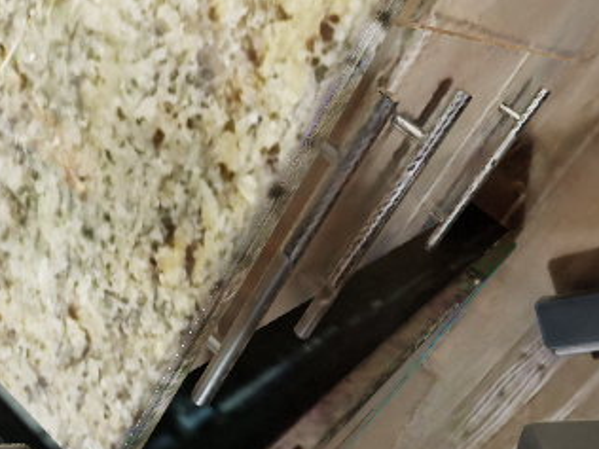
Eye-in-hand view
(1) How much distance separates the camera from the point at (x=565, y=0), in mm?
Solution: 582 millimetres.
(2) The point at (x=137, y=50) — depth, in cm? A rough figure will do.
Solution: 27 centimetres.
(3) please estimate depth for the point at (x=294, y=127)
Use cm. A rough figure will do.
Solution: 24 centimetres.
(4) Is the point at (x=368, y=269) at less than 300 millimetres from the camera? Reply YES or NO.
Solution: NO.
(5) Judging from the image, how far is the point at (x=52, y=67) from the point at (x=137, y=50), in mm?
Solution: 48 millimetres.
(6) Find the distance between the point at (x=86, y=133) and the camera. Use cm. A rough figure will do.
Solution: 29 centimetres.
